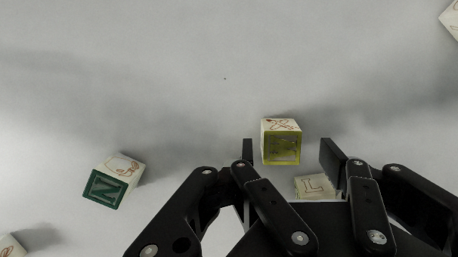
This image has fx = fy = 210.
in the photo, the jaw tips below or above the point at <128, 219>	above
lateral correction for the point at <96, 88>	left
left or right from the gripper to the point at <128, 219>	left
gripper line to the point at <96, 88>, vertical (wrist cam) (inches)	up: 1.8
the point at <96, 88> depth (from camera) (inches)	7.0
